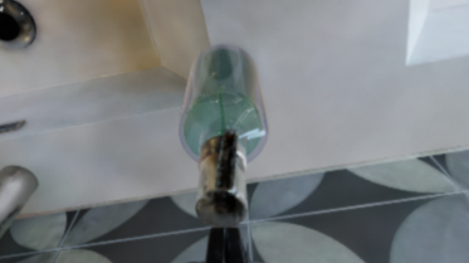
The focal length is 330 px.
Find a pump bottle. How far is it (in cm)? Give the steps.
Pixel: (209, 112)
Opposite edges: (183, 102), (263, 104)
Size in pixels = √((263 - 183)² + (104 - 102)²) = 80 px
Real size ≈ 6.1 cm
Depth = focal length × real size / size in pixels = 330 × 6.1 / 80 = 25.2 cm
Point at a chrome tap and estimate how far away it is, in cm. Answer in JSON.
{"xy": [5, 200], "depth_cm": 36.1}
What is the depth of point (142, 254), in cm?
35.0
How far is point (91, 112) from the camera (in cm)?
39.6
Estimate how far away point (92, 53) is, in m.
0.467
